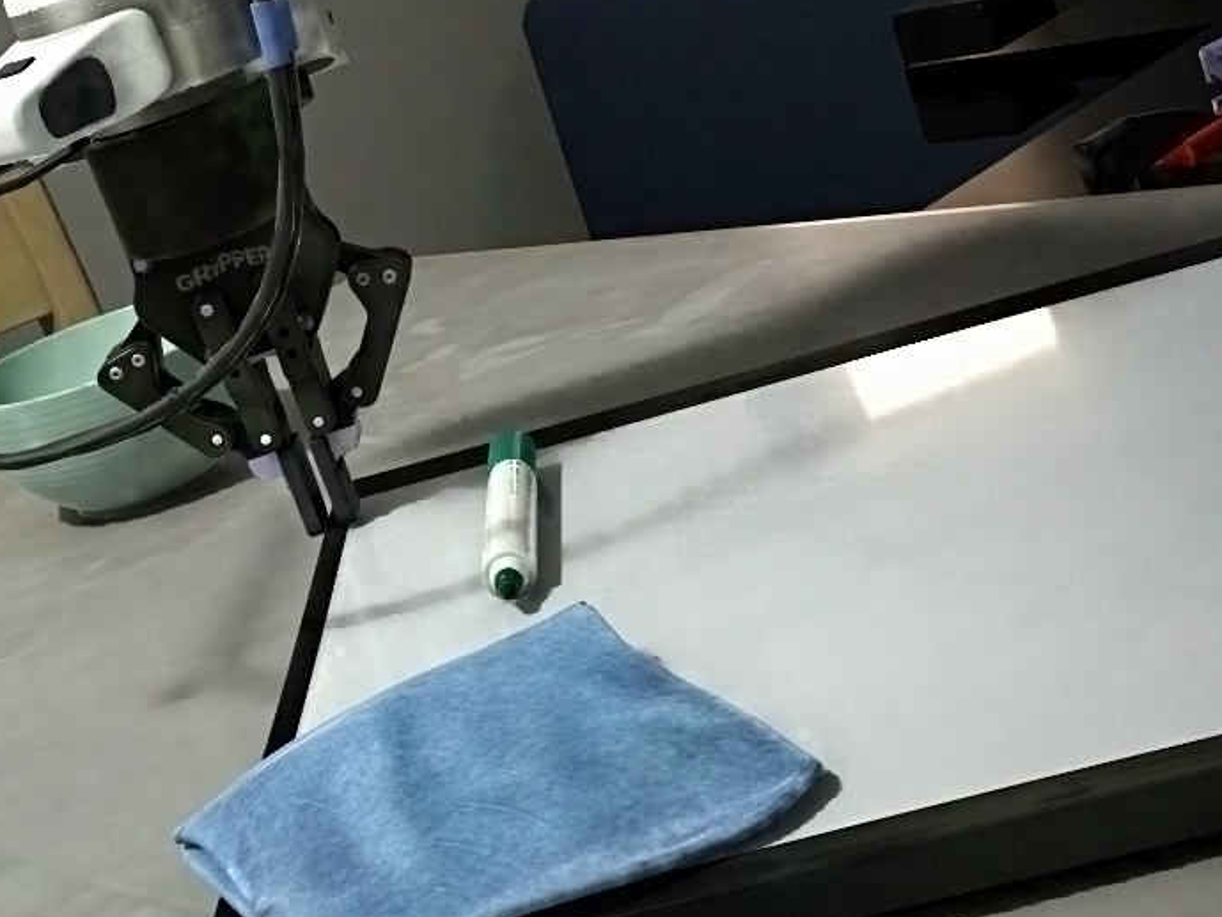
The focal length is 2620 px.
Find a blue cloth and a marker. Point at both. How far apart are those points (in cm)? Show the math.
Blue cloth: pixel (570, 788), depth ≈ 68.7 cm
Marker: pixel (518, 580), depth ≈ 87.8 cm
Gap in the image plane ≈ 4.0 cm
Depth gap = 87.8 − 68.7 = 19.1 cm
Straight-line distance = √(gap in the image plane² + depth gap²) = √(4.0² + 19.1²) = 19.5 cm
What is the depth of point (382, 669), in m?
0.870
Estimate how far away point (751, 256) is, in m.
1.325
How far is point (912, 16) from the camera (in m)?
1.765
